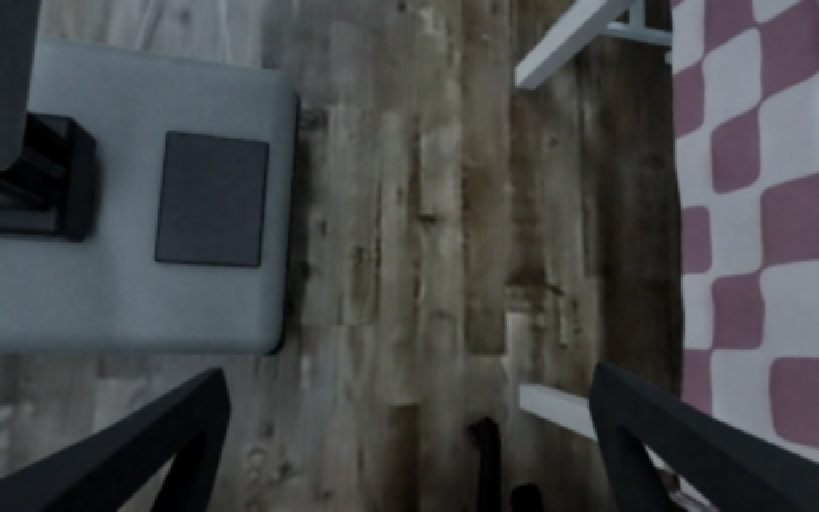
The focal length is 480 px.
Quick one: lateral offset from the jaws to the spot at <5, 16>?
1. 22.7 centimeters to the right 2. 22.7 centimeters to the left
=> 2.
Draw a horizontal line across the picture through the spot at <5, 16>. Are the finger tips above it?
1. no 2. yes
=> 1.
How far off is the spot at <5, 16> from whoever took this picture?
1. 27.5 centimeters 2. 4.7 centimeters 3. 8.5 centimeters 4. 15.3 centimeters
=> 1.
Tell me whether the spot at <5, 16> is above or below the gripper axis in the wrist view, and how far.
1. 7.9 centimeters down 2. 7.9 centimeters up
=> 2.
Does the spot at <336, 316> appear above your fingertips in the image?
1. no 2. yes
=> 2.
